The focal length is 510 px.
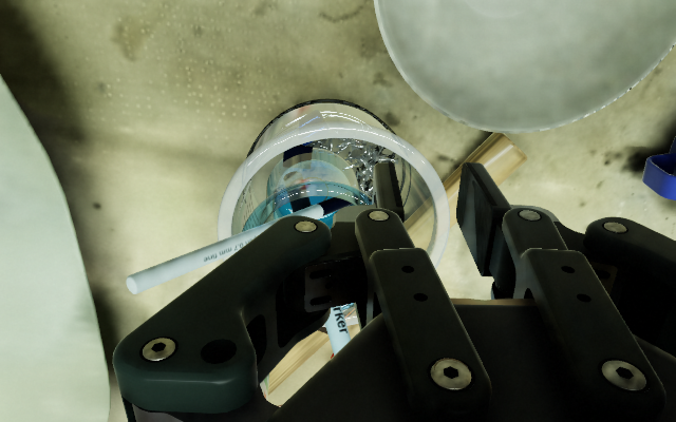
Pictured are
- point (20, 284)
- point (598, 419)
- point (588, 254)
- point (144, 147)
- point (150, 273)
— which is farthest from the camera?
point (144, 147)

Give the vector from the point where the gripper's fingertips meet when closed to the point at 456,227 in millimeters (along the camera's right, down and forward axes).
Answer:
(46, 18, 148)

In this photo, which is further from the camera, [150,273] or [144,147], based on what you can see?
[144,147]

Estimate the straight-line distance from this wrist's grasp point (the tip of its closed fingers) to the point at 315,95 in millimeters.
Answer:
119

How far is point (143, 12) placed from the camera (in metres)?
0.24

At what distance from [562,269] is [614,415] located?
1.34 inches

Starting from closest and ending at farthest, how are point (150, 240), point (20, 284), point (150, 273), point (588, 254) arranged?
1. point (588, 254)
2. point (150, 273)
3. point (20, 284)
4. point (150, 240)

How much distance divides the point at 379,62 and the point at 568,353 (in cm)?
21.0

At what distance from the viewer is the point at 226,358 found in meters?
0.09

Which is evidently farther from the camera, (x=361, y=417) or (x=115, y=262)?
(x=115, y=262)

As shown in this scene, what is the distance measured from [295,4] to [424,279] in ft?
0.63

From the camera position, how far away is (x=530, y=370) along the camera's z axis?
0.274 feet

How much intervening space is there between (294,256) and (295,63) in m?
0.17

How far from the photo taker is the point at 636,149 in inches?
11.96

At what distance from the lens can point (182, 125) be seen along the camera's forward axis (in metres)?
0.27

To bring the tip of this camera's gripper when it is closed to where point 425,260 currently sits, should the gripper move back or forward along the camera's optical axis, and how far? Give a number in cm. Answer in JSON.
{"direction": "back", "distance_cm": 7.1}

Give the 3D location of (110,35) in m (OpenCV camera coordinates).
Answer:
(-0.110, -0.085, 0.246)

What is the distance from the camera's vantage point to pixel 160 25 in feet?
0.81

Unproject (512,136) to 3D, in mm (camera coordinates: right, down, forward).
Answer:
(101, -43, 292)

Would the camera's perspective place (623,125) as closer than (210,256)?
No

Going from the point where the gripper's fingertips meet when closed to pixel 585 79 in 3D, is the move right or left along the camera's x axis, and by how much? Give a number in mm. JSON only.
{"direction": "right", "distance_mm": 89}

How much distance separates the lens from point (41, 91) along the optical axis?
25.6 cm

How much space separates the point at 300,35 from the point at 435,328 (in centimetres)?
20.4

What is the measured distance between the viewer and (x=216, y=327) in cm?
9.0

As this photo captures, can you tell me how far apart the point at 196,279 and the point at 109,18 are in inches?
6.26

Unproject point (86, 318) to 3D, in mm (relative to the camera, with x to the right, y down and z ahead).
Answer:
(-132, 56, 265)

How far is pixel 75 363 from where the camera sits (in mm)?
287
